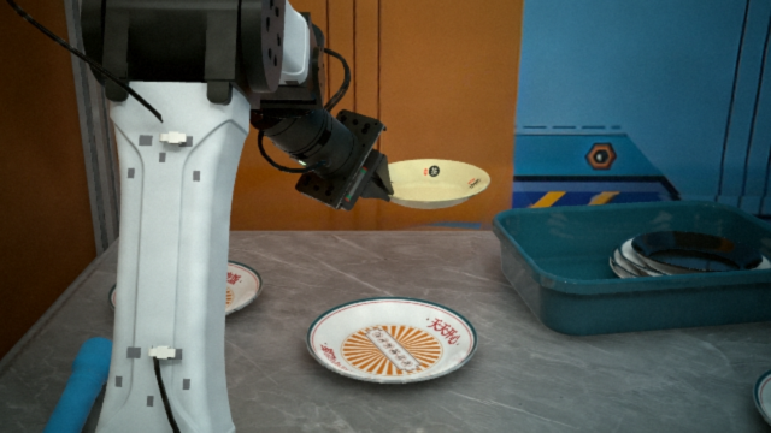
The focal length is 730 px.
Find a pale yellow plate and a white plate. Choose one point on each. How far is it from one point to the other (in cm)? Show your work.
Pale yellow plate: pixel (441, 176), depth ~ 92.8 cm
White plate: pixel (357, 344), depth ~ 77.1 cm
Offset across the image ~ 21.1 cm
Depth offset = 92.8 - 77.1 = 15.7 cm
Distance = sqrt(offset across the image**2 + depth offset**2) = sqrt(21.1**2 + 15.7**2) = 26.3 cm
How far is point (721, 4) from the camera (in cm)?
103.9
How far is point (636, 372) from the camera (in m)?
0.74
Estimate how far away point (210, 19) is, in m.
0.36
